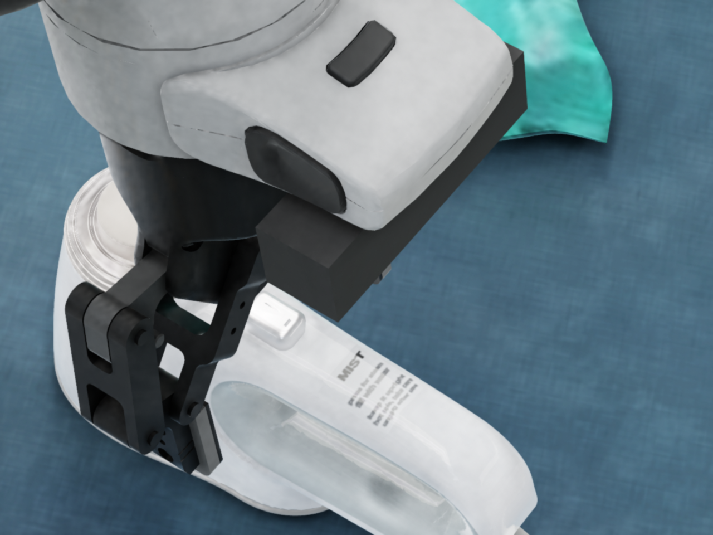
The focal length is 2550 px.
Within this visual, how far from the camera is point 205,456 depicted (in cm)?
81.9

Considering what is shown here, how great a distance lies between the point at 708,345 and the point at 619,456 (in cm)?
5.9

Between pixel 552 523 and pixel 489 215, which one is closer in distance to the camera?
pixel 552 523

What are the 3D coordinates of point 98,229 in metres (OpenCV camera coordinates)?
(-0.087, -0.013, 0.861)

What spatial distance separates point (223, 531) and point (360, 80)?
11.23 inches

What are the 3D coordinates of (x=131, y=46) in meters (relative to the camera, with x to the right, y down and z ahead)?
(-0.059, -0.058, 0.666)

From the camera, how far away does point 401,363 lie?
0.952 meters

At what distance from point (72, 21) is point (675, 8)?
16.63 inches

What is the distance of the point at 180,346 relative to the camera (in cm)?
78.5

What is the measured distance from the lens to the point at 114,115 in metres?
0.695

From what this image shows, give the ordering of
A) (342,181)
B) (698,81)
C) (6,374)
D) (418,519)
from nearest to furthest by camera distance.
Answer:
(342,181), (418,519), (6,374), (698,81)

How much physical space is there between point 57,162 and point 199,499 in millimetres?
154

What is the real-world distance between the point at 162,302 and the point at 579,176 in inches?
10.01

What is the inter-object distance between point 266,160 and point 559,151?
0.339 metres

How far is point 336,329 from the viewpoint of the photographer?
0.860 m

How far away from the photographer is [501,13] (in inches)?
38.85

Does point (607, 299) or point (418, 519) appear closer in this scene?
point (418, 519)

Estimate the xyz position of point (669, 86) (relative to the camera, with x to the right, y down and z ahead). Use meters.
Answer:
(0.125, -0.072, 1.018)

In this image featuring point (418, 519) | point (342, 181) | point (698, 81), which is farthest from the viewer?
point (698, 81)

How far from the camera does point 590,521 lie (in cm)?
92.3

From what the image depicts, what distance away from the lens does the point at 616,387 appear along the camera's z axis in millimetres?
951

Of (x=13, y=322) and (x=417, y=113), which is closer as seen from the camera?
(x=417, y=113)

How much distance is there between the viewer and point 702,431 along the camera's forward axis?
94.3 cm
